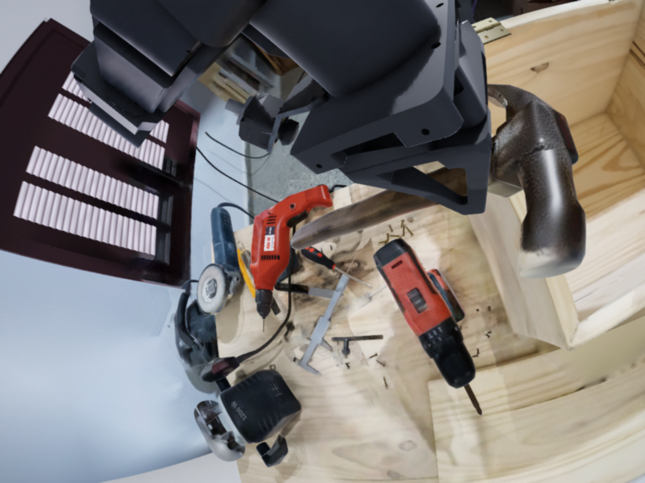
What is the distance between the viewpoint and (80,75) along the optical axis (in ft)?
0.529

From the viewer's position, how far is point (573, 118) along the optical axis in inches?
16.38

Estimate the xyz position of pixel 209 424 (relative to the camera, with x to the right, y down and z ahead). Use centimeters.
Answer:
(-26.5, 43.0, 56.7)

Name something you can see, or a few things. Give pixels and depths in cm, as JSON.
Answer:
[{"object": "red corded drill", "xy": [266, 239], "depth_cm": 67.6}, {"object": "brass hinge", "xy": [481, 26], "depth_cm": 25.1}, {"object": "black router", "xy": [251, 417], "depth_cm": 52.8}, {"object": "red cordless drill", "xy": [434, 335], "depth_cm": 30.6}, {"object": "circular saw", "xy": [205, 333], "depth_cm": 91.2}, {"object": "metal caliper", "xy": [317, 328], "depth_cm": 62.0}]

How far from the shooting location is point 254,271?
674 millimetres

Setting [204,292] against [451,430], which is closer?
[451,430]

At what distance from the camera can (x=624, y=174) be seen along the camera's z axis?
36.3cm

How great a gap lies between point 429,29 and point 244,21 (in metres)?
0.062

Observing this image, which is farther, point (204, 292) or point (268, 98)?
point (204, 292)

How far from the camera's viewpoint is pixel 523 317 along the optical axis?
0.316m

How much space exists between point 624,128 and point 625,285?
484mm

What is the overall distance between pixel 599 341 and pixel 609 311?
347 mm

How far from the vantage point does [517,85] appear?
0.328 metres

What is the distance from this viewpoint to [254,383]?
1.810 ft

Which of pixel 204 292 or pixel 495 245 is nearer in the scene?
pixel 495 245

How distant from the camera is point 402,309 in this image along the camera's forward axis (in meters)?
0.335

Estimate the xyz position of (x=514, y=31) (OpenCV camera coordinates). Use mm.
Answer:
(232, -254, 238)

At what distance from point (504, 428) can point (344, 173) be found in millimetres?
544
